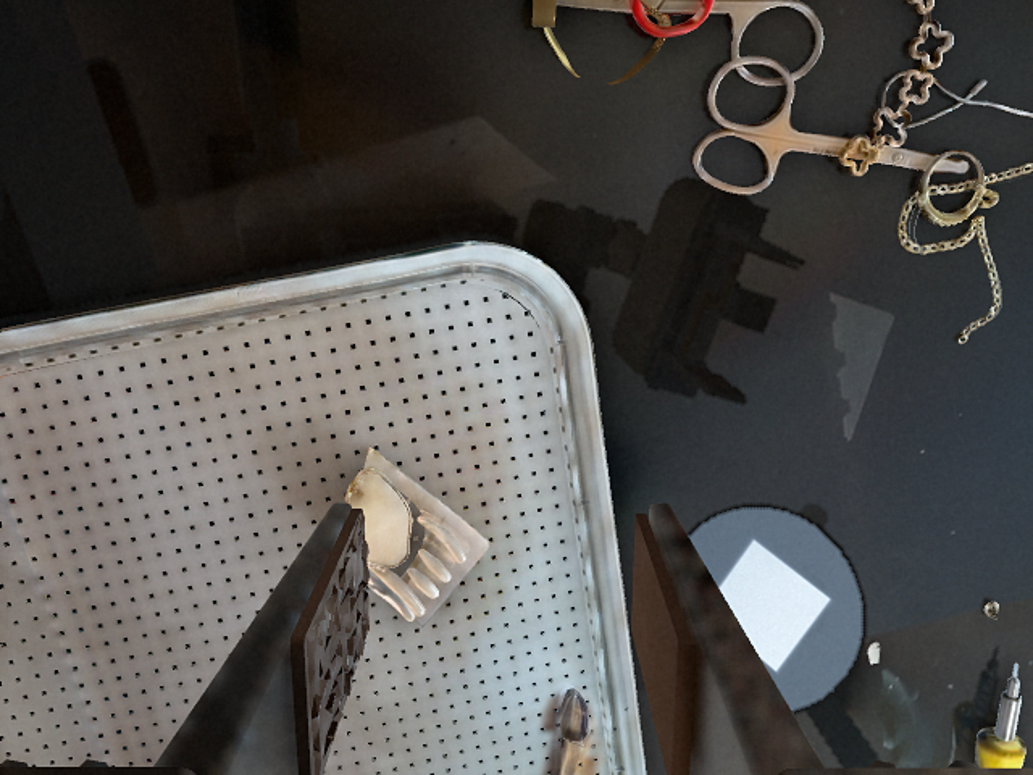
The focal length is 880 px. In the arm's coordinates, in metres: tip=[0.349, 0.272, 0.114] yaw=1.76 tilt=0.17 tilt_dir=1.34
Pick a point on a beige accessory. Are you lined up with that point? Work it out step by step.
Beige accessory: pixel (384, 515)
Going straight down, the gripper lands at: (447, 376)
Gap right in the image ~ -0.022 m
Gap up in the image ~ -0.042 m
Image right, in the arm's axes = (cos(yaw), sin(yaw)) = (cos(1.76), sin(1.76)) = (-0.188, 0.982)
Image up, in the arm's axes = (-sin(yaw), cos(yaw)) = (-0.982, -0.188)
Move = gap right * image right + gap up * image up = -0.022 * (-0.188, 0.982) + (-0.042) * (-0.982, -0.188) = (0.045, -0.014) m
Target = tip + move = (0.349, 0.272) + (0.045, -0.014) = (0.394, 0.258) m
Length of the move = sqrt(0.045**2 + (-0.014)**2) = 0.047 m
Lined up (within 0.02 m)? 0.047 >= 0.02, so no
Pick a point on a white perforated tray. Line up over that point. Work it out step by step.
White perforated tray: pixel (204, 312)
Going straight down, the gripper lands at: (447, 376)
Gap right in the image ~ -0.072 m
Gap up in the image ~ 0.025 m
Image right, in the arm's axes = (cos(yaw), sin(yaw)) = (cos(1.76), sin(1.76)) = (-0.188, 0.982)
Image up, in the arm's axes = (-sin(yaw), cos(yaw)) = (-0.982, -0.188)
Move = gap right * image right + gap up * image up = -0.072 * (-0.188, 0.982) + 0.025 * (-0.982, -0.188) = (-0.011, -0.075) m
Target = tip + move = (0.349, 0.272) + (-0.011, -0.075) = (0.338, 0.197) m
Length of the move = sqrt((-0.011)**2 + (-0.075)**2) = 0.076 m
Lined up already (within 0.02 m)? 0.076 >= 0.02, so no
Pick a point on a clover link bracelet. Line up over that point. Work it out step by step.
Clover link bracelet: pixel (907, 81)
Going straight down, the gripper lands at: (447, 376)
Gap right in the image ~ 0.146 m
Gap up in the image ~ 0.089 m
Image right, in the arm's axes = (cos(yaw), sin(yaw)) = (cos(1.76), sin(1.76)) = (-0.188, 0.982)
Image up, in the arm's axes = (-sin(yaw), cos(yaw)) = (-0.982, -0.188)
Move = gap right * image right + gap up * image up = 0.146 * (-0.188, 0.982) + 0.089 * (-0.982, -0.188) = (-0.115, 0.127) m
Target = tip + move = (0.349, 0.272) + (-0.115, 0.127) = (0.234, 0.399) m
Length of the move = sqrt((-0.115)**2 + 0.127**2) = 0.171 m
Lined up already (within 0.02 m)? 0.171 >= 0.02, so no
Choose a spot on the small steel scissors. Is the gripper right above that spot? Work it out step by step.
Small steel scissors: pixel (775, 141)
Going straight down, the gripper lands at: (447, 376)
Gap right in the image ~ 0.104 m
Gap up in the image ~ 0.072 m
Image right, in the arm's axes = (cos(yaw), sin(yaw)) = (cos(1.76), sin(1.76)) = (-0.188, 0.982)
Image up, in the arm's axes = (-sin(yaw), cos(yaw)) = (-0.982, -0.188)
Move = gap right * image right + gap up * image up = 0.104 * (-0.188, 0.982) + 0.072 * (-0.982, -0.188) = (-0.090, 0.089) m
Target = tip + move = (0.349, 0.272) + (-0.090, 0.089) = (0.259, 0.361) m
Length of the move = sqrt((-0.090)**2 + 0.089**2) = 0.127 m
Lined up (within 0.02 m)? 0.127 >= 0.02, so no
